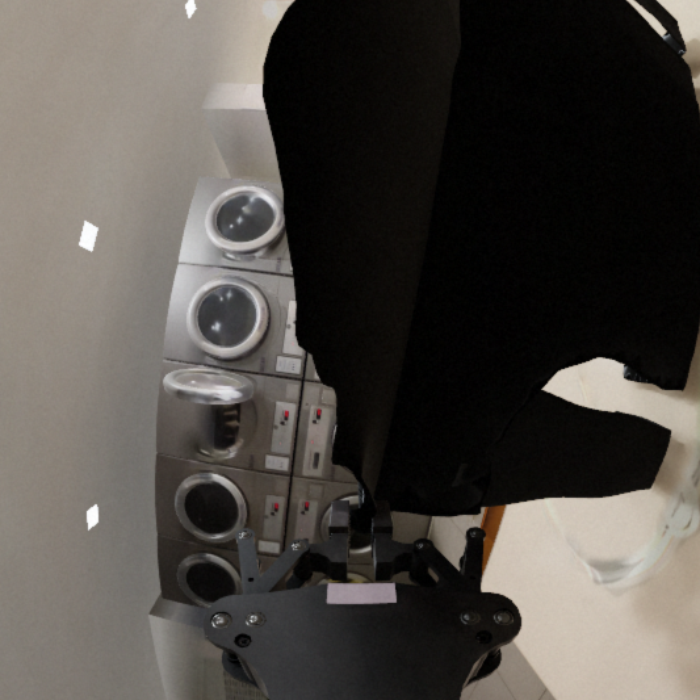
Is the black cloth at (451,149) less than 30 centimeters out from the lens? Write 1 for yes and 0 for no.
1
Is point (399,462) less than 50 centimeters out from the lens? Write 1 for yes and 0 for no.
1
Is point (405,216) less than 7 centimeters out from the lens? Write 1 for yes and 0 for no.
0
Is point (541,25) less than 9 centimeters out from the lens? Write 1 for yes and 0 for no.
0
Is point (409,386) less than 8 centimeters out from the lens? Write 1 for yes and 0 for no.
0
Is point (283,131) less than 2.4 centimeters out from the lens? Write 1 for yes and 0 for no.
0
